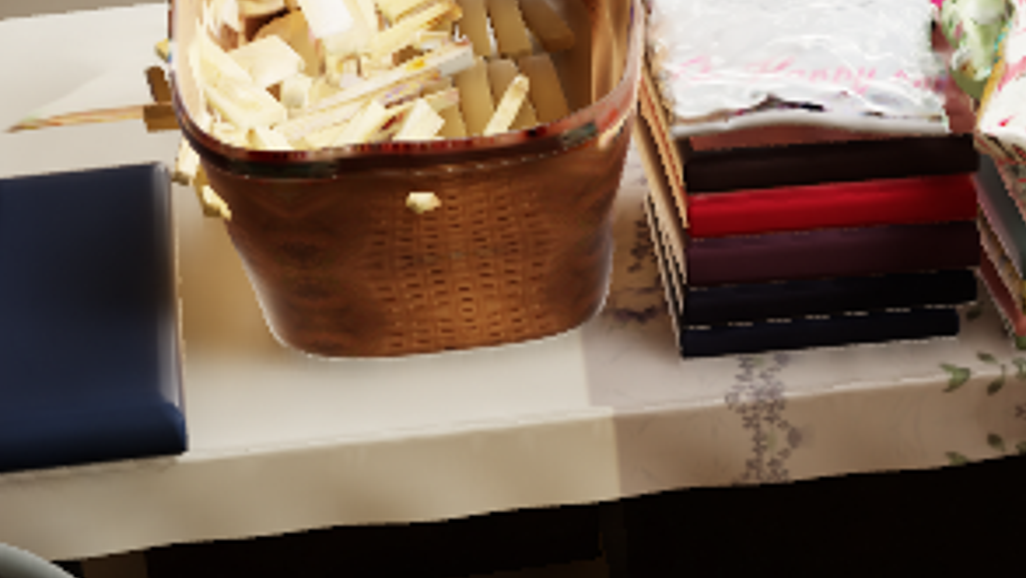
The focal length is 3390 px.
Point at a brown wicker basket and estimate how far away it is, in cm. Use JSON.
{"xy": [548, 239], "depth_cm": 277.0}
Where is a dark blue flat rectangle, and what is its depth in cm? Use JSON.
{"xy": [64, 366], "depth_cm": 280.7}
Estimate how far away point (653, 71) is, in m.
2.792
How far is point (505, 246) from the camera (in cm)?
276.7
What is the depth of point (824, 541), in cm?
338.9
